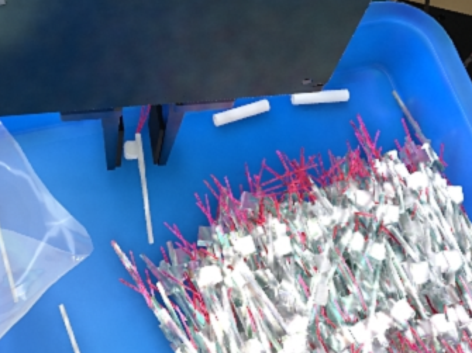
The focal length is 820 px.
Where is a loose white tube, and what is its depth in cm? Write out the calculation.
Position in the image: (233, 116)
Opposite edges: (214, 120), (268, 104)
Span in pixels = √((268 − 214)² + (120 − 104)²) = 56 px
Real span ≈ 3.1 cm
Distance = focal length × real span / span in pixels = 820 × 3.1 / 56 = 45.4 cm
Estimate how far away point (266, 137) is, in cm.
44.6
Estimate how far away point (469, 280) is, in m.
0.377
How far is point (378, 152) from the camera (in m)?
0.413
